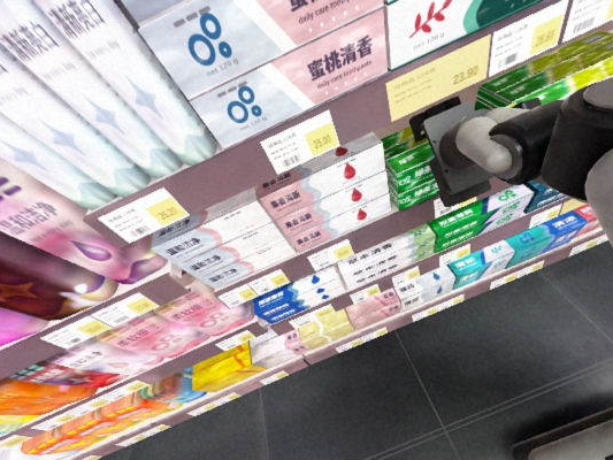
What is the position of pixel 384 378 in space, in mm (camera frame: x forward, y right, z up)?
(860, 287, -532)

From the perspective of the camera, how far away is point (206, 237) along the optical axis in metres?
0.377

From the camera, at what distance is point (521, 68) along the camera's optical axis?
41.2 cm

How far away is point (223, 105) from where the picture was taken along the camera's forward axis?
24.7 centimetres

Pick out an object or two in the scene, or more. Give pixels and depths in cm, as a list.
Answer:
- toothpaste box (307,75): 24.4 cm

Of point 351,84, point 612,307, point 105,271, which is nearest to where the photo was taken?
point 351,84

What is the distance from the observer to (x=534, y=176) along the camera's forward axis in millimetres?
190

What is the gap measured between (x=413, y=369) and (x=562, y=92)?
860mm

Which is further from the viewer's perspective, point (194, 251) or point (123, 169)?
point (194, 251)

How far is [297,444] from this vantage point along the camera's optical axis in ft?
2.778

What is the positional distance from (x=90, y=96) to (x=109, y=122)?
2.3 centimetres

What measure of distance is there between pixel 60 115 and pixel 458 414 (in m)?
1.093

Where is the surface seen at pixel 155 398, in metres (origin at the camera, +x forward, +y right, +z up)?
(0.741, -0.428, -0.487)

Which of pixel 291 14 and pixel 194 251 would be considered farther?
pixel 194 251

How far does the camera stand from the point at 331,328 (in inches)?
28.41

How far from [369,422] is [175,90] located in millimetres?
1019

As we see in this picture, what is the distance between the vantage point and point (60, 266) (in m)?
0.355

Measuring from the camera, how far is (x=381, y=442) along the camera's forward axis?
2.524ft
